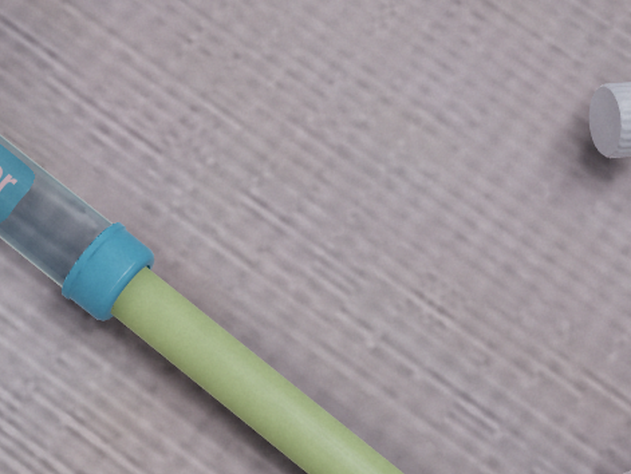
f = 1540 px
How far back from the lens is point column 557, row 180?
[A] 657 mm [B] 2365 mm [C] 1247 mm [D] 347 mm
A
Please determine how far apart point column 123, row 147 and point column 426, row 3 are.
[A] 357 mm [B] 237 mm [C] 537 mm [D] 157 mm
D
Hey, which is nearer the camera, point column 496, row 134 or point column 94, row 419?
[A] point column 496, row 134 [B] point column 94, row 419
B
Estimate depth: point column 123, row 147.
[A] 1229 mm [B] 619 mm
B
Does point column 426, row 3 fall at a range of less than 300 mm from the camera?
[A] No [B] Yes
A
